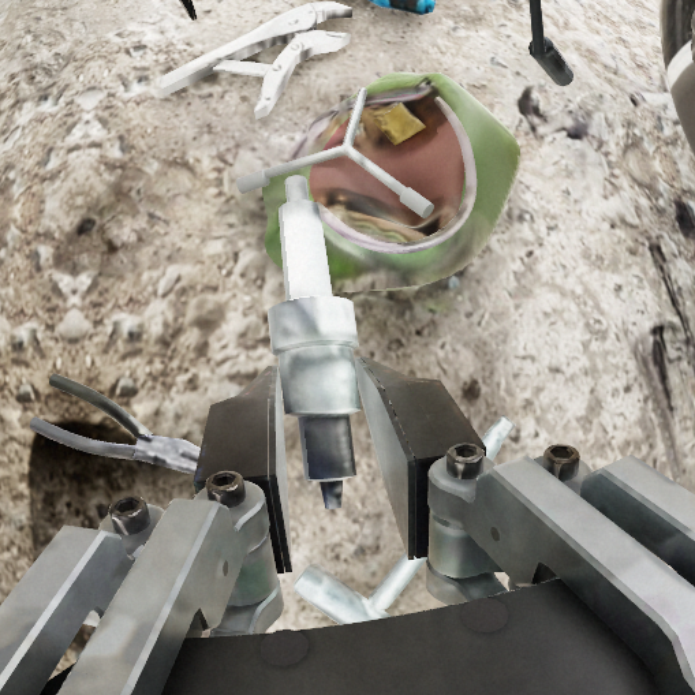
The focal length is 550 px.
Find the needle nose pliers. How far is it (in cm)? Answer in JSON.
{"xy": [187, 462], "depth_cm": 33.4}
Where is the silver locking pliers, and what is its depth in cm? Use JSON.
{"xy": [302, 43], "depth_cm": 41.6}
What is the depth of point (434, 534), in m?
0.07
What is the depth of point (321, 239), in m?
0.14
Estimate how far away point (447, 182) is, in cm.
33.5
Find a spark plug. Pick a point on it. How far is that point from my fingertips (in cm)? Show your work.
Where the fingertips would meet: pixel (317, 371), depth: about 13.8 cm
Spark plug: pixel (302, 329), depth: about 12.5 cm
Forward = object depth - fingertip depth = 12.5 - 13.8 = -1.3 cm
Right of the fingertips: about -0.4 cm
Down from the fingertips: about -1.1 cm
Total distance = sqrt(forward^2 + right^2 + down^2) = sqrt((-1.3)^2 + (-0.4)^2 + (-1.1)^2) = 1.7 cm
